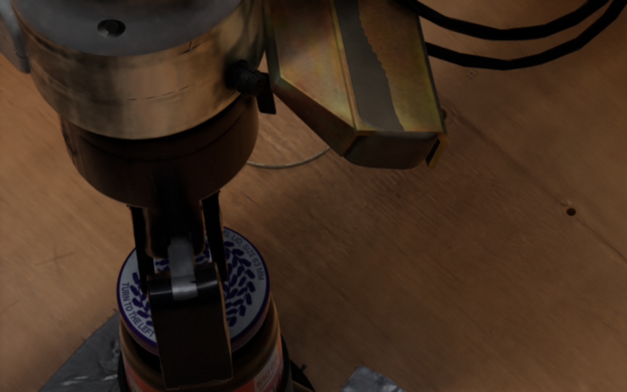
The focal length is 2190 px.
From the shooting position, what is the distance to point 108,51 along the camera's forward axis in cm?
73.1

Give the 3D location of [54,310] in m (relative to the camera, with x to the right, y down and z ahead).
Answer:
(-0.129, 0.057, 1.093)

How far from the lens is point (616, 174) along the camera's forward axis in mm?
1129

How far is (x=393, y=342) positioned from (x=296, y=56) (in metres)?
0.321

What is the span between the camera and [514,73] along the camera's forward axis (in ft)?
3.828

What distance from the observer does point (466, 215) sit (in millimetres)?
1117

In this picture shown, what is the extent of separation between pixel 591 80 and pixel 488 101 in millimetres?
57

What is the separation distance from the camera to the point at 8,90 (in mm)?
1171

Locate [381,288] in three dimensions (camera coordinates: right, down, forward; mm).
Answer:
(34, 46, 1095)

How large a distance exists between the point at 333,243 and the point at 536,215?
10.5 cm

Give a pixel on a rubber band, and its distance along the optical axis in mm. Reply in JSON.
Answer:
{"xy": [305, 162], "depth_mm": 1137}

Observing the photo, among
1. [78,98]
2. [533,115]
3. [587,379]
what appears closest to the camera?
[78,98]

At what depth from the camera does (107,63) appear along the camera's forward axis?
738 millimetres

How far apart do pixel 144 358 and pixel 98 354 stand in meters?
0.139

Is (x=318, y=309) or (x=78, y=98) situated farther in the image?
(x=318, y=309)

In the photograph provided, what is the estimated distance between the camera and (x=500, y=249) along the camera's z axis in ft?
3.627

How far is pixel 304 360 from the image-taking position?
3.521 ft

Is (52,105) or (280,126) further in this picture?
(280,126)
